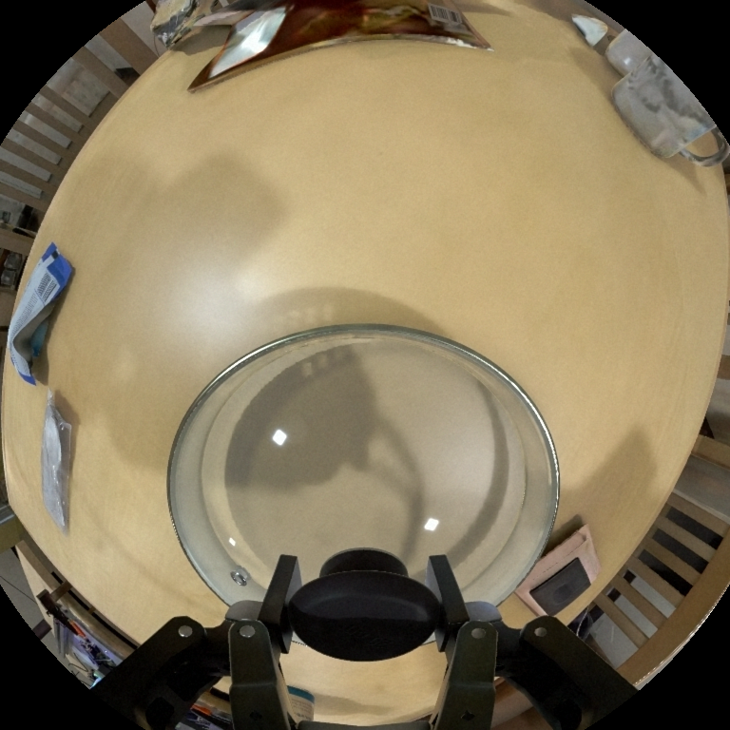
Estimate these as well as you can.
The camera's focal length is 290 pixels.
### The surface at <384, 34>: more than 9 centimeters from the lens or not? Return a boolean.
true

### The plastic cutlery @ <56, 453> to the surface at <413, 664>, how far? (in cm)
39.6 centimeters

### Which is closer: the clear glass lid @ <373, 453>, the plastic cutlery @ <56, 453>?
the clear glass lid

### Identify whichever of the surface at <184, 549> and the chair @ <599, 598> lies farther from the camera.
the chair @ <599, 598>

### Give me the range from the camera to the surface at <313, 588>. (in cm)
7.1 centimeters

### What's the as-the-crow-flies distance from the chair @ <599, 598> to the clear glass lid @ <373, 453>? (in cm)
62.2 centimeters

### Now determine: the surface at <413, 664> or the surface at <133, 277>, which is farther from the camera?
the surface at <413, 664>

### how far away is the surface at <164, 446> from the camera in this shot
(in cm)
16.3 centimeters

